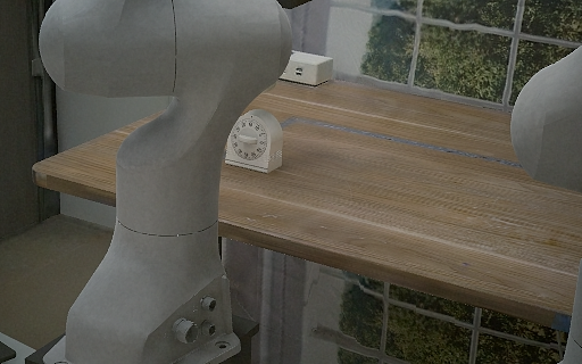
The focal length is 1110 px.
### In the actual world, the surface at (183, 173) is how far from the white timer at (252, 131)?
Looks like 0.60 meters.

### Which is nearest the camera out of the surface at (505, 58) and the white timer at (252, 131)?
The white timer at (252, 131) is nearer.

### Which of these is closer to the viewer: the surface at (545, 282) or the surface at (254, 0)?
The surface at (254, 0) is closer to the camera.

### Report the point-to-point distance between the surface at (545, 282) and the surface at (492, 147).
About 0.52 meters apart.

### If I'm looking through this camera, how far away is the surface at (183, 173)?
It's 1.14 meters away.

